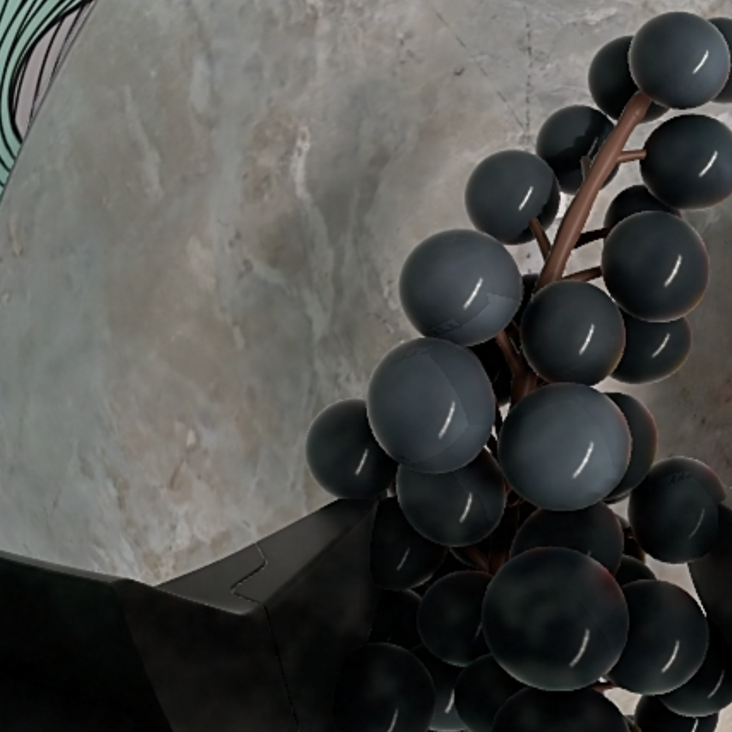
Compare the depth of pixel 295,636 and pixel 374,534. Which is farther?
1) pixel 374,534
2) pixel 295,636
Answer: 1
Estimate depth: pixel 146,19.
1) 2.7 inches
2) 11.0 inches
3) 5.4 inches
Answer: 2
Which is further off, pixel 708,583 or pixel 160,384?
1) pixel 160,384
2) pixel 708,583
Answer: 1
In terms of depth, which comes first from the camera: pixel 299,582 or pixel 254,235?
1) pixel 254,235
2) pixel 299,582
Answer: 2
